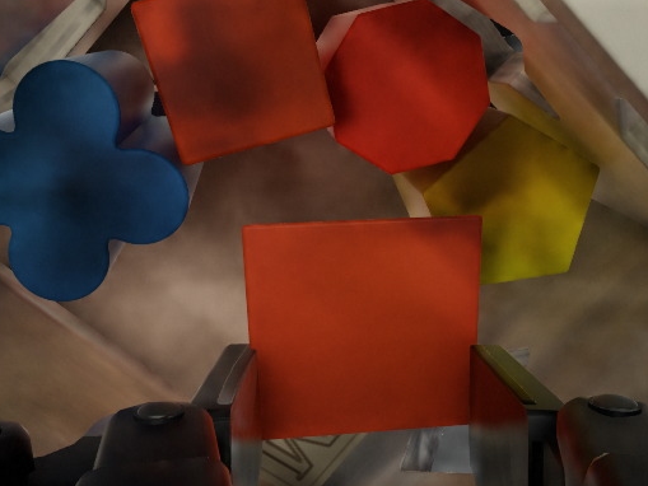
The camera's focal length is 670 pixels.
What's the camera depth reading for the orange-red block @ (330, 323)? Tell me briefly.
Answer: Roughly 4.4in from the viewpoint.
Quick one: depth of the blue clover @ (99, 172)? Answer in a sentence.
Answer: I'd say 4.5in.
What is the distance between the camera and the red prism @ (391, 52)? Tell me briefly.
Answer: 5.1in.
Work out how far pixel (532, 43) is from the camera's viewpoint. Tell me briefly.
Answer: 4.3in, roughly.
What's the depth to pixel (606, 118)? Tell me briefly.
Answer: 4.4in from the camera.
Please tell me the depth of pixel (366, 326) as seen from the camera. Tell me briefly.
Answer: Approximately 4.5in.
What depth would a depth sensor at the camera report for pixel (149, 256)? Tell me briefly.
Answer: Maybe 7.2in.
